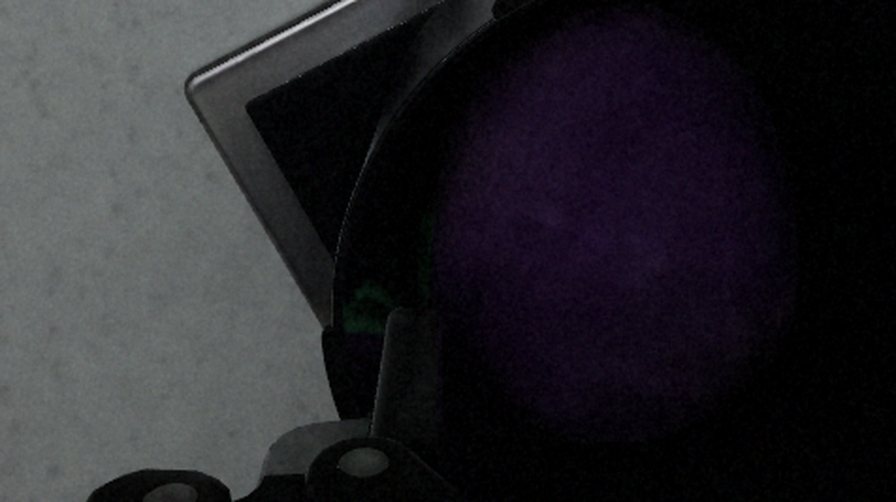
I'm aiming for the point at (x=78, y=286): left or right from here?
Left.
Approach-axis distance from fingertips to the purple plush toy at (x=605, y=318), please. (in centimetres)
3.4 centimetres more.
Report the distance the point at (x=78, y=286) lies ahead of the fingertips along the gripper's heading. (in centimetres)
About 10.0 centimetres.
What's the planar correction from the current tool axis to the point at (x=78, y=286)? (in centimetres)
In the gripper's frame, pointing the fingers straight at the point at (x=78, y=286) calls for a shift of 12.1 centimetres to the left and 3.6 centimetres down.
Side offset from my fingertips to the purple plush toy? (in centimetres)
Should be 0.7 centimetres to the left.
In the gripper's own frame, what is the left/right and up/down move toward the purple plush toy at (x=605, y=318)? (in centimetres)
Move 0.7 centimetres to the left and 1.2 centimetres down.
